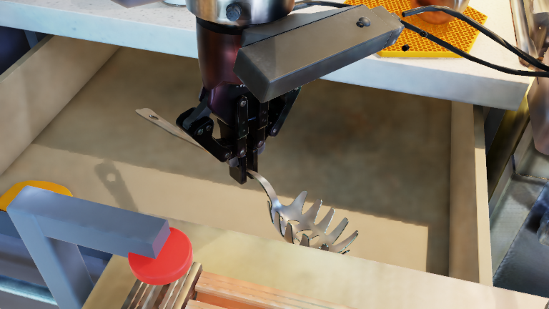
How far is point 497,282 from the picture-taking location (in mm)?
695

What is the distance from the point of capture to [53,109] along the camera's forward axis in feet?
2.507

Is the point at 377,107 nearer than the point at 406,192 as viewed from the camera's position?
No

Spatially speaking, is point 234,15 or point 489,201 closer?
point 234,15

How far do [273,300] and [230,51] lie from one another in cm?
19.0

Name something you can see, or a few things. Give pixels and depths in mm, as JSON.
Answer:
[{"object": "pasta server", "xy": [295, 210], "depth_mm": 488}]

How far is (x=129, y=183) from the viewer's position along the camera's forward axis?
26.51 inches

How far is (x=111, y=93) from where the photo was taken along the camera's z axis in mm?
817

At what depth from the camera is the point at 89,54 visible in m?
0.829

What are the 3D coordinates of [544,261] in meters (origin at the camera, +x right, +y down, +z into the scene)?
(0.347, 0.137, 0.644)

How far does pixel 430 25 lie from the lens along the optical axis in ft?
1.983

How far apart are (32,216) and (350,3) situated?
0.477 m

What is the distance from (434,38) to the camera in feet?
1.467

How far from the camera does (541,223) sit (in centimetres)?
58.6

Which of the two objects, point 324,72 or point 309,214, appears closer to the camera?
point 324,72

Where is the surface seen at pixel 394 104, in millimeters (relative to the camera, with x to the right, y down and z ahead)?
(195, -81, 810)

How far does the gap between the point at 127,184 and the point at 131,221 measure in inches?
15.57

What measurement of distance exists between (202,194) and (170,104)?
0.663 ft
